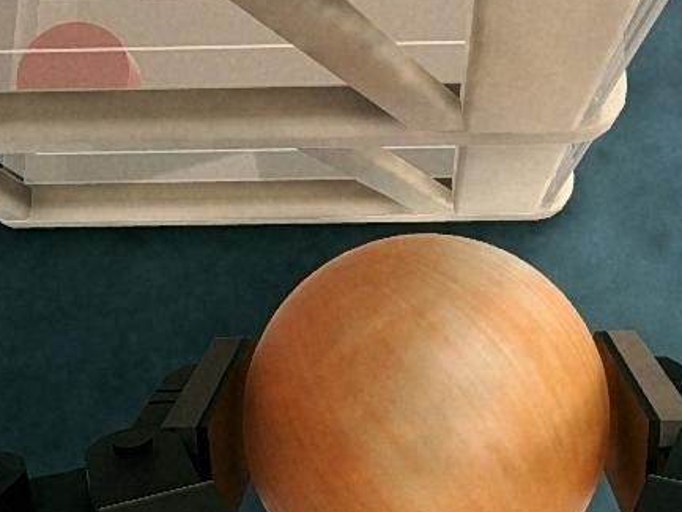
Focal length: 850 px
Operator: What is the depth value of the orange ball near (424, 419)? Use a full sentence.
Robot: Seen from the camera, the orange ball near (424, 419) lies at a depth of 11.6 centimeters.
Operator: Estimate the distance between the camera and point (596, 167). Use a full sentence.
Robot: From where the picture was taken, point (596, 167) is about 22.9 centimeters away.
Operator: Which is at a greater distance from the camera, point (125, 386) or point (656, 498)? Use a full sentence.
Robot: Of point (125, 386) and point (656, 498), the more remote from the camera is point (125, 386).
Operator: Give an estimate of the distance between point (329, 122) and the orange ball near (424, 419). Use a full sentence.
Robot: The actual distance between point (329, 122) and the orange ball near (424, 419) is close to 7.0 centimeters.
Operator: Quick one: point (501, 211) or point (329, 122), which is farther out from the camera? Use a full sentence.
Robot: Between point (329, 122) and point (501, 211), the one lying at greater depth is point (501, 211).
Operator: distance camera point (467, 331)
Use a full sentence.
Robot: In camera coordinates, point (467, 331) has a depth of 12.0 centimeters.
Operator: what is distance of point (243, 185) to the camera
Use a full sentence.
Robot: Looking through the camera, point (243, 185) is about 23.0 centimeters away.
